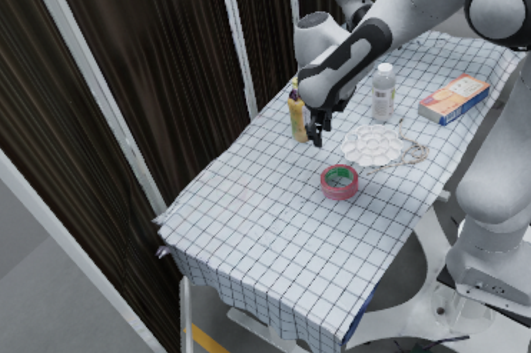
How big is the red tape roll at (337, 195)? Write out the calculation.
True size ~ 9.9 cm
Edges: (320, 182), (357, 182)
Size in pixels = 357 - 320 = 37 px
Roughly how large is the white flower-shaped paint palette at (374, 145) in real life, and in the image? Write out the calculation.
True size ~ 18.2 cm
Edges: (340, 145), (403, 145)
Size in pixels = 403 - 340 = 63 px
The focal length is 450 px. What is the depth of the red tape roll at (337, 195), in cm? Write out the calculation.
Distance = focal length * true size / size in pixels = 450 * 9.9 / 37 = 120.4 cm
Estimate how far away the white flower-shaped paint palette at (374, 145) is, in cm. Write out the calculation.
Distance = focal length * true size / size in pixels = 450 * 18.2 / 63 = 130.0 cm
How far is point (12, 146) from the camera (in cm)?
78.7
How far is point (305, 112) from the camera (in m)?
1.321
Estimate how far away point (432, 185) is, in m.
1.228
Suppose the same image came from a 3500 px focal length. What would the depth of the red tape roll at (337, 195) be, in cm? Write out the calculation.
Distance = focal length * true size / size in pixels = 3500 * 9.9 / 37 = 936.5 cm
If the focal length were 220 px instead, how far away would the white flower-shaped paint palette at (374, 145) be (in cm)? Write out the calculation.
Distance = focal length * true size / size in pixels = 220 * 18.2 / 63 = 63.6 cm
